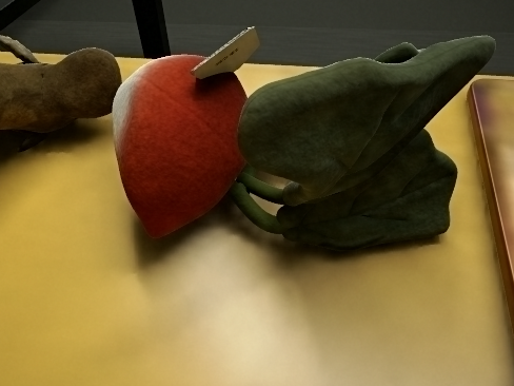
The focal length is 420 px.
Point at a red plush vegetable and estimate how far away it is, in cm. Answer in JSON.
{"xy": [183, 104], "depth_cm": 17.3}
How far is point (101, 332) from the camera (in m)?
0.184
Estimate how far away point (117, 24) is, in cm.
202.3
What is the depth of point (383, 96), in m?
0.122
